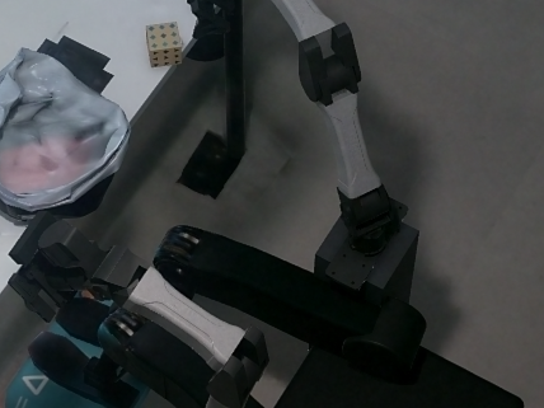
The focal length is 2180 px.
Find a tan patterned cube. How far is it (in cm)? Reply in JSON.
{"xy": [160, 40], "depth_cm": 402.0}
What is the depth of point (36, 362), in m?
4.487
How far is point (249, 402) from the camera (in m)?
3.883
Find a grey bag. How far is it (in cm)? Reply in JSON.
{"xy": [41, 142], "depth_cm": 394.3}
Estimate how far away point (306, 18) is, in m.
3.713
